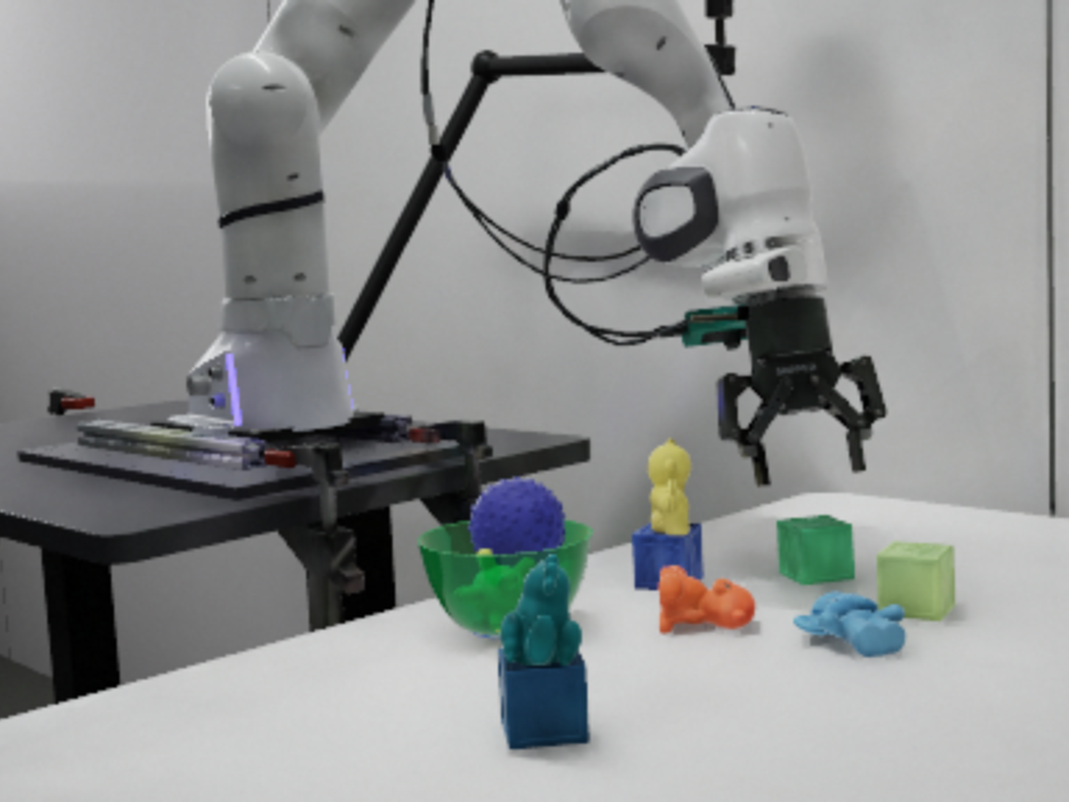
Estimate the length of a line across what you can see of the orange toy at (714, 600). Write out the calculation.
Physical size ≈ 7.9 cm
Endpoints: (660, 600), (754, 600)
Size in the image = 754 - 660 = 94 px
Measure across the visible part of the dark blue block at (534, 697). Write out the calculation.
Physical size ≈ 5.6 cm
Endpoints: (501, 699), (586, 695)
Size in the image = √((586 - 501)² + (699 - 695)²) = 85 px
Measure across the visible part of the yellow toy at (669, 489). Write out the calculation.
Physical size ≈ 9.3 cm
Endpoints: (669, 439), (669, 533)
Size in the image = 533 - 439 = 94 px
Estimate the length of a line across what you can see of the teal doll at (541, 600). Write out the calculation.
Physical size ≈ 6.8 cm
Endpoints: (541, 562), (541, 665)
Size in the image = 665 - 562 = 103 px
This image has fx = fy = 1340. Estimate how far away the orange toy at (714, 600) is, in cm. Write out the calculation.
Distance from the camera = focal length × physical size / size in the image = 1340 × 7.9 / 94 = 112.6 cm
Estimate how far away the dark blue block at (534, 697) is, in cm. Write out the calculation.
Distance from the camera = focal length × physical size / size in the image = 1340 × 5.6 / 85 = 88.3 cm
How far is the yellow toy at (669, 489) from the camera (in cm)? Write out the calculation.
Distance from the camera = focal length × physical size / size in the image = 1340 × 9.3 / 94 = 132.6 cm
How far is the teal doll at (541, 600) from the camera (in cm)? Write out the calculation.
Distance from the camera = focal length × physical size / size in the image = 1340 × 6.8 / 103 = 88.5 cm
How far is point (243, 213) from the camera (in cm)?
137.1
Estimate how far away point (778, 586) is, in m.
1.27
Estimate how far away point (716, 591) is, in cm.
113.0
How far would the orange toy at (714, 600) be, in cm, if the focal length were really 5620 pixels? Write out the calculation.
Distance from the camera = focal length × physical size / size in the image = 5620 × 7.9 / 94 = 472.3 cm
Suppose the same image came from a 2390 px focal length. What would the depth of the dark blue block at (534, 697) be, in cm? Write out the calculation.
Distance from the camera = focal length × physical size / size in the image = 2390 × 5.6 / 85 = 157.5 cm
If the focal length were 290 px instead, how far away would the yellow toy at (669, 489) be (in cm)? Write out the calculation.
Distance from the camera = focal length × physical size / size in the image = 290 × 9.3 / 94 = 28.7 cm
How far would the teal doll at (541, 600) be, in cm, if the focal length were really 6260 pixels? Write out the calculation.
Distance from the camera = focal length × physical size / size in the image = 6260 × 6.8 / 103 = 413.3 cm
